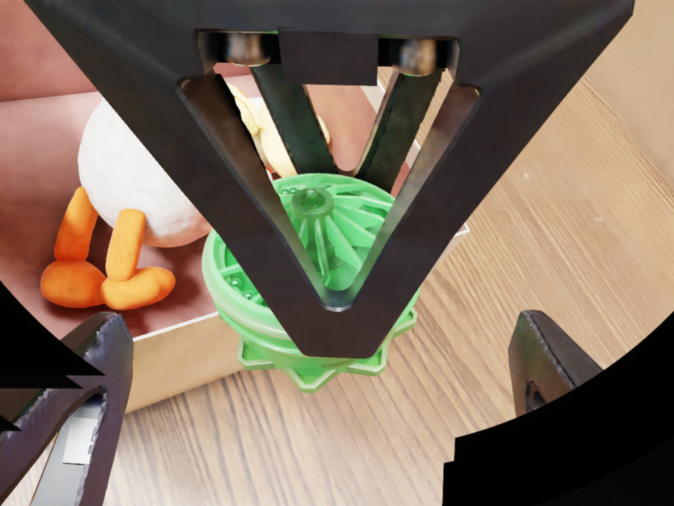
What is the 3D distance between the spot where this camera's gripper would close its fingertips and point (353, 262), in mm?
17

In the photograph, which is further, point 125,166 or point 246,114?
point 246,114

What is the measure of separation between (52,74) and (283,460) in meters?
0.237

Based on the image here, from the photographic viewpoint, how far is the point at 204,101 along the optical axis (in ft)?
0.253

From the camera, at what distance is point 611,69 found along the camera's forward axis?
487 millimetres

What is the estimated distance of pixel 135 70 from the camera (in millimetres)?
68

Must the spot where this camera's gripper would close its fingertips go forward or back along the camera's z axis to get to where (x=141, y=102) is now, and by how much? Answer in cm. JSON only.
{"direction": "back", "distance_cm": 4.4}

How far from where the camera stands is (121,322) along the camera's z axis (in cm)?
11.2

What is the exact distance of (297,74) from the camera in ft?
0.222

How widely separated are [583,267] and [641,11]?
0.747 feet

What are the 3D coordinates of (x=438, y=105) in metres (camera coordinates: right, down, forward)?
(0.077, -0.112, 0.427)

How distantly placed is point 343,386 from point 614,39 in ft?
1.277

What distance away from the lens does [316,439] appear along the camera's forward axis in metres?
0.277

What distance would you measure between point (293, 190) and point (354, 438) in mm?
177

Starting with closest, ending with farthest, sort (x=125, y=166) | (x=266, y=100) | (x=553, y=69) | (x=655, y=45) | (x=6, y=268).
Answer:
(x=553, y=69) → (x=266, y=100) → (x=125, y=166) → (x=6, y=268) → (x=655, y=45)

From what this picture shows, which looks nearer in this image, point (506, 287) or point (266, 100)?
point (266, 100)

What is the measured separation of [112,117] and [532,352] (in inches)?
8.14

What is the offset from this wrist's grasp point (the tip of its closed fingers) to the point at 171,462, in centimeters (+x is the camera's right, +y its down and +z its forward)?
(-7.0, 7.5, 13.7)

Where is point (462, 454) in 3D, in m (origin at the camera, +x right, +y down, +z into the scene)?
(0.004, 0.006, 0.017)

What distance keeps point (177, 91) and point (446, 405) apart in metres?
0.269

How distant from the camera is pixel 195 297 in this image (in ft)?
0.956

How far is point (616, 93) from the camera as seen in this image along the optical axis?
48.7 centimetres

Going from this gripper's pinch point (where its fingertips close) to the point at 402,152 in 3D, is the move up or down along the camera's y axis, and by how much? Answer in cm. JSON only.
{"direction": "up", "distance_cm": 4.3}

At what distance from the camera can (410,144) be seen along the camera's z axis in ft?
0.479

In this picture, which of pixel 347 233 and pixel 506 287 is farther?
pixel 506 287

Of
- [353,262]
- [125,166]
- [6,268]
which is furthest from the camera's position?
[6,268]

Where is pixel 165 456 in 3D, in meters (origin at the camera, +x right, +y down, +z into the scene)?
(-0.076, 0.090, 0.253)
